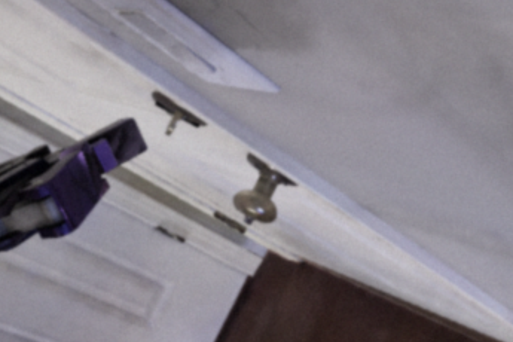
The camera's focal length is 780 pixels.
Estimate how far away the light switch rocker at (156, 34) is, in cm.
47.9
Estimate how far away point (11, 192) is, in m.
0.384
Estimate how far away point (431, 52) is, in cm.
32.2
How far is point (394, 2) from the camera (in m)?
0.293
